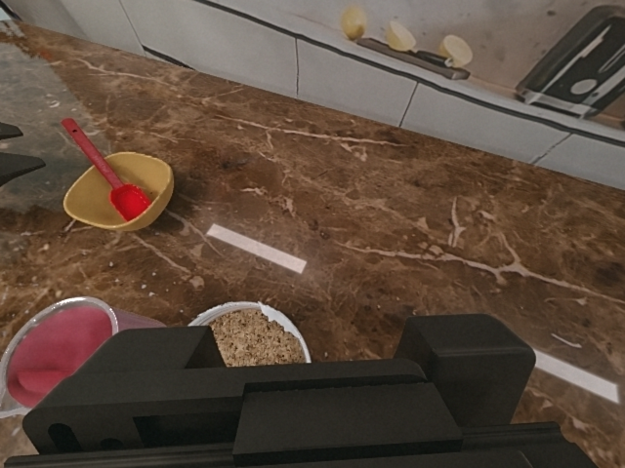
### Which one is less deep in the scene, the point at (398, 183) or the point at (216, 300)?
Out of the point at (398, 183) and the point at (216, 300), closest to the camera is the point at (216, 300).

### Distance between the red spoon seen at (121, 199) and the point at (376, 301) please
Give it in cm.
Measured in 3D, the distance from the red spoon seen at (121, 199) to the point at (376, 301) is 29.5cm.

### The red spoon seen at (121, 199) is how far from the camera, in cm?
The red spoon seen at (121, 199) appears at a camera distance of 26.4cm.

### distance from camera to the point at (421, 282), in cm?
The distance from the camera to the point at (421, 282) is 24.6cm.

